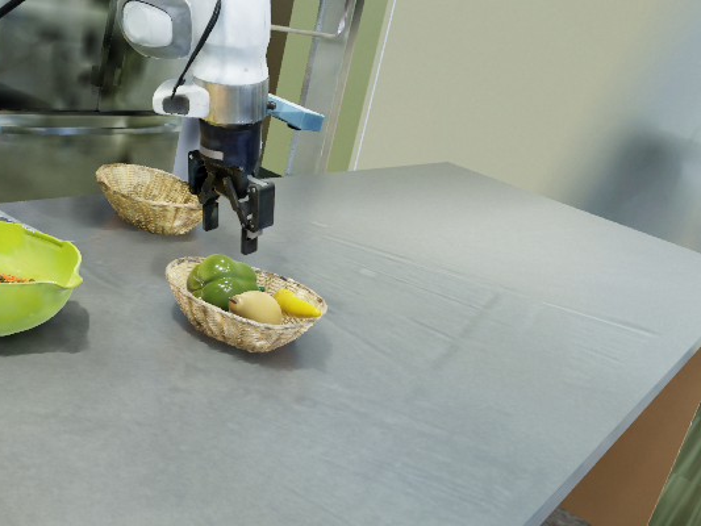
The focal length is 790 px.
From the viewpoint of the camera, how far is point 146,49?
0.895 m

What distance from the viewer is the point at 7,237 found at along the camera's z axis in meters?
0.979

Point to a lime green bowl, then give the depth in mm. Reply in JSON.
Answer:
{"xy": [13, 308], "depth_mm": 838}

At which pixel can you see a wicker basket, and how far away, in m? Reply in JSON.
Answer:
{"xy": [165, 216], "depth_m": 1.288}

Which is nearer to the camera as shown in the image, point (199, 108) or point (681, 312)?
point (199, 108)

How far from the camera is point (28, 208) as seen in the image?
1.295m

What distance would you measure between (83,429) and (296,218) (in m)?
0.861

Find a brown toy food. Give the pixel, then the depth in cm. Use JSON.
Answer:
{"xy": [251, 310], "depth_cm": 95.1}

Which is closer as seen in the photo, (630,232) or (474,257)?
(474,257)

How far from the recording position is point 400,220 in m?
1.754

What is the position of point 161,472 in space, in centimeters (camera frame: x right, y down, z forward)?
(-17.6, 19.5, 73.8)

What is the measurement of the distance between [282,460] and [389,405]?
19.8cm

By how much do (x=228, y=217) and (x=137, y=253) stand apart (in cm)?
29.2

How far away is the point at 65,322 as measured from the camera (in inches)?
37.96

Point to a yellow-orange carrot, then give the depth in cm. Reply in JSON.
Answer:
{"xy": [296, 308], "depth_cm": 96.7}

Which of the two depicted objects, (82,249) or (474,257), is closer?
(82,249)

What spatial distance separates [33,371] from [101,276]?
0.281 m

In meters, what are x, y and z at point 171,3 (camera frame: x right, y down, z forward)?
(-0.194, -0.281, 0.858)

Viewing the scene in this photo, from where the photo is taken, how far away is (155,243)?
4.192ft

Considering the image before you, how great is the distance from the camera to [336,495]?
2.513ft

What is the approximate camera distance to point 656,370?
1266 millimetres
